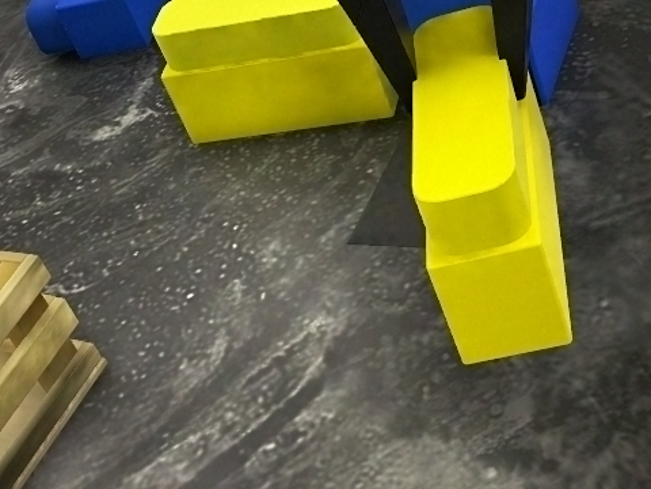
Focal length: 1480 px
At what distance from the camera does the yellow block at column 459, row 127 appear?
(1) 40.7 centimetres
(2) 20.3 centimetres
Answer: 1
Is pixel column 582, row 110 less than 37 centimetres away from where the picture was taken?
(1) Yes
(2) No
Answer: 2
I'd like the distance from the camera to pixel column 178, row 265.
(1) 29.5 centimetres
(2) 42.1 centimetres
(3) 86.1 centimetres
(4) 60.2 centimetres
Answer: 4
